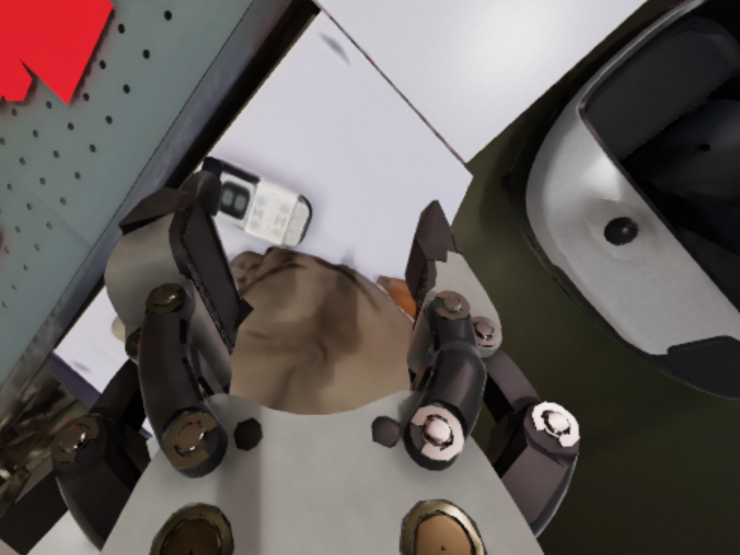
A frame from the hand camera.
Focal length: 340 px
Query: Is the small white keypad phone sitting left or right of the fingertips? Reply in plain English.
Result: For alignment with the small white keypad phone, the direction of travel is left.
Query: fingertips to the small white keypad phone, forward component along the gripper's pointing direction only? In millimeters, please. Reply in plain English.
Result: The axial distance from the jaws to the small white keypad phone is 118 mm.
Query: What is the distance that the fingertips are from the surface at <357, 380>? In millimeters, please. Reply in plain English.
Result: Right now, the surface at <357, 380> is 213 mm from the gripper tips.
Query: Camera view: the surface at <45, 21> left or right of the gripper? Reply in plain English.
Result: In this image, the surface at <45, 21> sits on the gripper's left.
Query: distance left right from fingers to the surface at <249, 254>? In millimeters, please. Reply in plain English.
Result: The lateral move that lines the hand up with the surface at <249, 254> is 62 mm to the left.
Query: Project the fingertip-to-surface at <45, 21> vector onto the approach axis: how long is it? In millimeters, please. Reply in plain English.
Result: Along the gripper's pointing direction, the surface at <45, 21> lies ahead of the fingertips by 215 mm.
Query: How far in front of the tool tip does the surface at <249, 254> sit along the approach axis, ignoring sideways offset? In millimeters, please. Reply in plain English.
Result: The surface at <249, 254> lies ahead of the gripper tips, along the gripper axis, by 98 mm.
